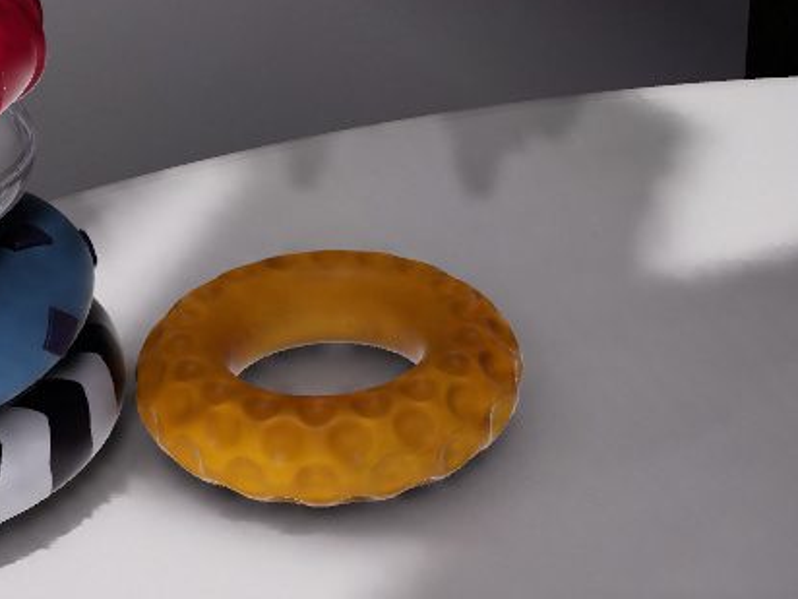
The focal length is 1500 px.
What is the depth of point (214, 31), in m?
1.626
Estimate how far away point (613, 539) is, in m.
0.300
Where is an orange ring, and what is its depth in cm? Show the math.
Pixel: (190, 398)
Edges: (136, 378), (520, 378)
Size in the image = 520 − 136 = 384 px
True size ≈ 8.5 cm
Depth = focal length × true size ÷ size in the image = 1500 × 8.5 ÷ 384 = 33.2 cm
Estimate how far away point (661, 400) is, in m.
0.341
